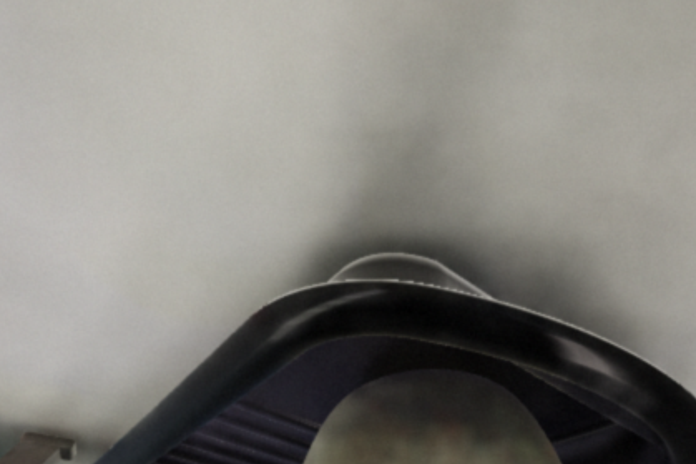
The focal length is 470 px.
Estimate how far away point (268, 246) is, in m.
0.114
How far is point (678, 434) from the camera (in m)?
0.114
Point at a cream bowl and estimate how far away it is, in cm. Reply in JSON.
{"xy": [452, 444], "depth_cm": 10.8}
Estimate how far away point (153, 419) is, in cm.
12.7
